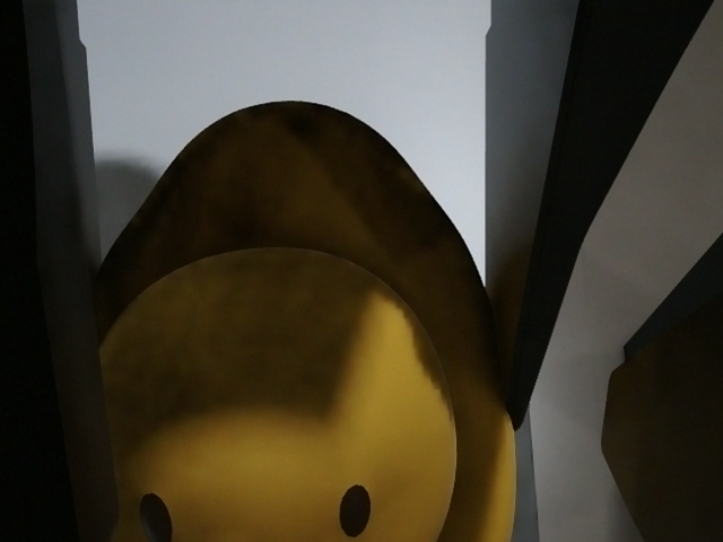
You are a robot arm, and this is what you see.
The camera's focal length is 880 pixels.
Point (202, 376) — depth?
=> roughly 0.090 m
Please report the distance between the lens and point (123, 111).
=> roughly 0.263 m
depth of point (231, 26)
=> roughly 0.280 m
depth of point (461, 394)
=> roughly 0.133 m
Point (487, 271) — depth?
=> roughly 0.152 m
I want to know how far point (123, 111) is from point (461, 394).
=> roughly 0.169 m
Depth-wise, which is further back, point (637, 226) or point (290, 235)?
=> point (637, 226)
